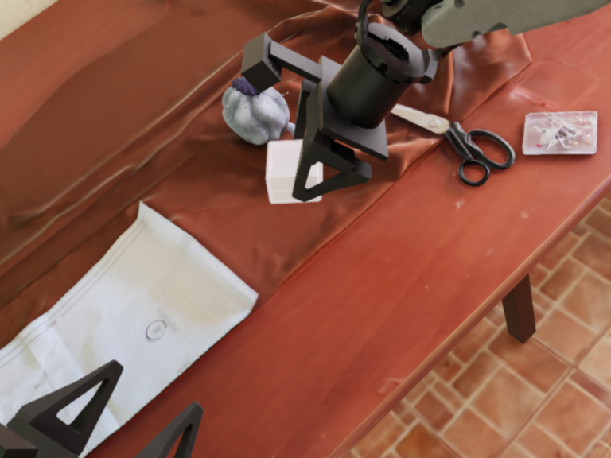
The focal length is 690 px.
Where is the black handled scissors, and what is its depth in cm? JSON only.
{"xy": [406, 111], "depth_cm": 84.2}
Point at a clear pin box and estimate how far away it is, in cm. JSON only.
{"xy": [549, 130], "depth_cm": 76.5}
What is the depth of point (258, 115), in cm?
82.7
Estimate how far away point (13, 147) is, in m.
1.02
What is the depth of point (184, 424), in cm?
50.3
